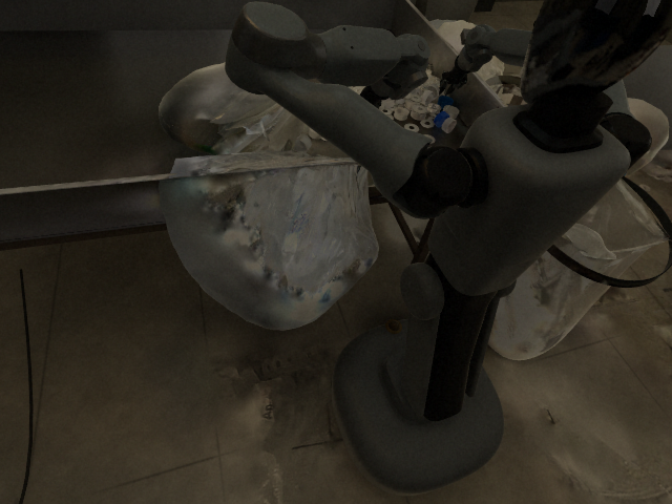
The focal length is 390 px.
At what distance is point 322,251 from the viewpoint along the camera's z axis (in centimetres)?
100.3

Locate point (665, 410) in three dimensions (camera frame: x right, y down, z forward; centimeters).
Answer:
(140.5, 67.5, 166.5)

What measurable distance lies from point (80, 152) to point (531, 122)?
1.220 m

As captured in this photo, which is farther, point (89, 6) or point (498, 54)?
point (89, 6)

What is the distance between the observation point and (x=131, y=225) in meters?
1.033

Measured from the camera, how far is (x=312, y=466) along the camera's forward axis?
1407 millimetres

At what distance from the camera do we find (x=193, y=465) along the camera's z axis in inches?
54.10

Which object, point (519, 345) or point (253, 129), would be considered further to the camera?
point (519, 345)

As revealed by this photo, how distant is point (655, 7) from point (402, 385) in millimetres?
1063

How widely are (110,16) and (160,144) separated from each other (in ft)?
2.740

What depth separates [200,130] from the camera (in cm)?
117.8

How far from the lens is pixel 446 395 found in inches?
45.56

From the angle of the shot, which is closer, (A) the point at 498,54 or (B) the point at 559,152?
(B) the point at 559,152

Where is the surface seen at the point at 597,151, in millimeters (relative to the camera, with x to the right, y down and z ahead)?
(416, -159, 620)

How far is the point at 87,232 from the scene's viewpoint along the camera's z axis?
1.015 metres

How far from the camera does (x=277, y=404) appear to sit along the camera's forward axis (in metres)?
1.528

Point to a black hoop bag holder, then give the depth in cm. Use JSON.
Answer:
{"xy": [657, 208], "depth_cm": 129.6}

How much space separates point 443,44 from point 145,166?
120.5cm
